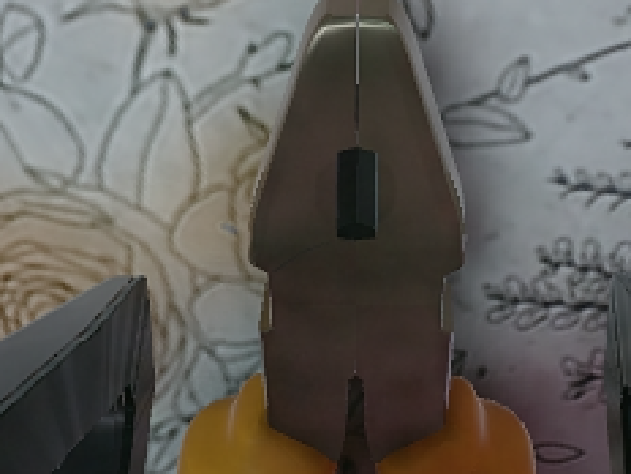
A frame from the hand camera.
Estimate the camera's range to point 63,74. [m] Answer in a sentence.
The camera is separated from point 63,74 by 0.199 m.
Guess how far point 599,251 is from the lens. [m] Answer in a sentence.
Along the camera's viewing axis, point 599,251 is 0.208 m out.
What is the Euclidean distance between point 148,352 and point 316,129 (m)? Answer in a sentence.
The distance from point 148,352 to point 316,129 is 0.032 m.
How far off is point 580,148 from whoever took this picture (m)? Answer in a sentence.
The distance between the lens and point 580,148 is 0.200 m.
